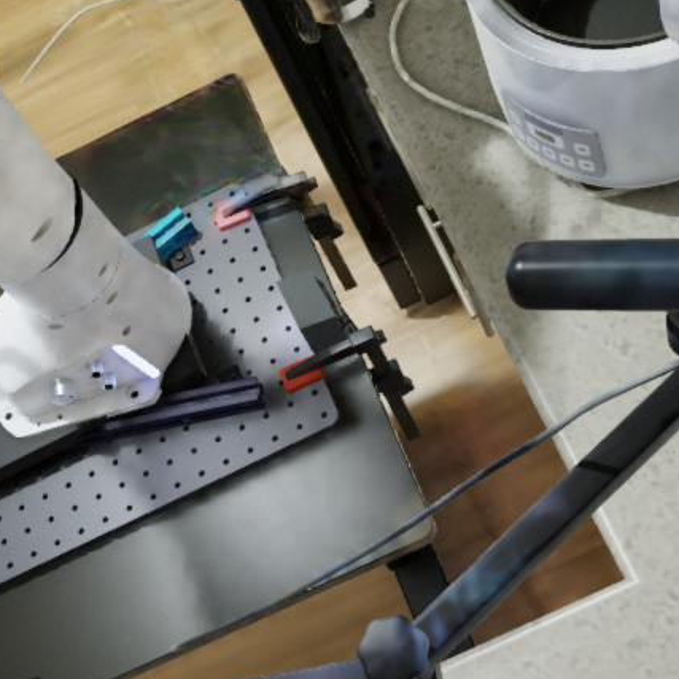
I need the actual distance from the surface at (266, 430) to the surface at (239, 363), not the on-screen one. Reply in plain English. Measured in 3D, the distance from the surface at (266, 430) to the surface at (239, 363) is 0.08 m.
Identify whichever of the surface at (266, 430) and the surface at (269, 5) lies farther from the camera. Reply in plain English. Of the pair the surface at (266, 430) and the surface at (269, 5), the one farther out is the surface at (269, 5).
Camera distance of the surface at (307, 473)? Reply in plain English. The surface at (307, 473) lies at roughly 1.24 m from the camera.
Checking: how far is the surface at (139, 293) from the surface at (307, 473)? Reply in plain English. A straight line from the surface at (139, 293) to the surface at (307, 473) would be 0.23 m long.
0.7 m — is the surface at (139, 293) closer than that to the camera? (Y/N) N.
